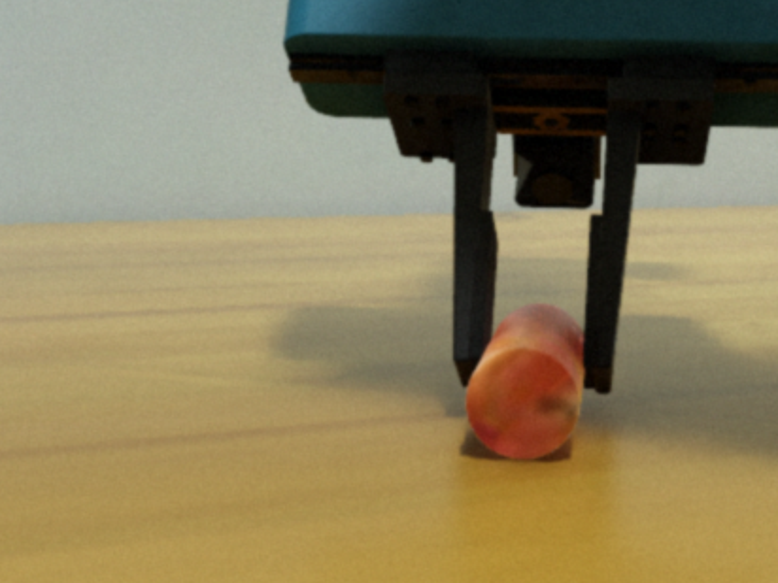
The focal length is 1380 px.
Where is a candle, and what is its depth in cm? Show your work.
Pixel: (518, 389)
Endpoints: (481, 357), (579, 406)
Size in the image = sqrt((579 - 481)**2 + (406 - 357)**2) = 110 px
Actual size ~ 2.5 cm
Depth = focal length * actual size / size in the image = 1380 * 2.5 / 110 = 31.4 cm
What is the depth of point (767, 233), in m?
0.869
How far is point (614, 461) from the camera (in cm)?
31.7
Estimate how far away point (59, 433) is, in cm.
33.5
